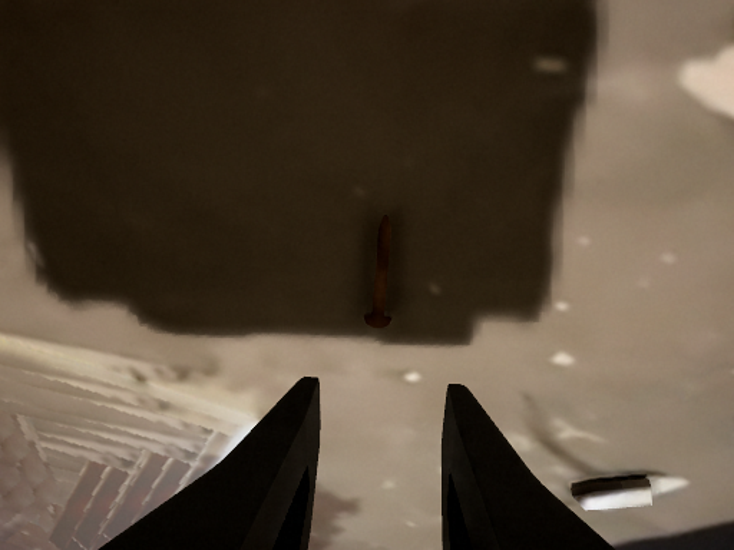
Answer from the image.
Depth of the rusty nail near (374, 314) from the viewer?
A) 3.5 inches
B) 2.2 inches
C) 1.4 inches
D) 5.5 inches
D

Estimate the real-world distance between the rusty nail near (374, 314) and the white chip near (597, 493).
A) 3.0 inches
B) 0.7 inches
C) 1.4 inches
A

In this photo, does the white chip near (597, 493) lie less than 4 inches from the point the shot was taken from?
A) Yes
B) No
B

